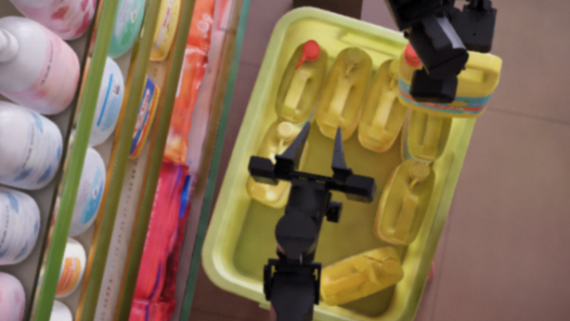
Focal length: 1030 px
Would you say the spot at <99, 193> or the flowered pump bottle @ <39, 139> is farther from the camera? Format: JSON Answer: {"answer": "spot at <99, 193>"}
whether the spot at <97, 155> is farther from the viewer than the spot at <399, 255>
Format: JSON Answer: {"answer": false}
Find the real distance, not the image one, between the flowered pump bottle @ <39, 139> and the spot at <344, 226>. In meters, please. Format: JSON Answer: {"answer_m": 0.86}
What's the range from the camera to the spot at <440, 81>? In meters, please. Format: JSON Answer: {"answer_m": 1.41}
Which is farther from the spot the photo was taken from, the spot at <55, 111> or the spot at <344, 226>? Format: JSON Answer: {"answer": "spot at <344, 226>"}
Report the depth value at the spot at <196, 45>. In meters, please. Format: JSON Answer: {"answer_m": 2.26}
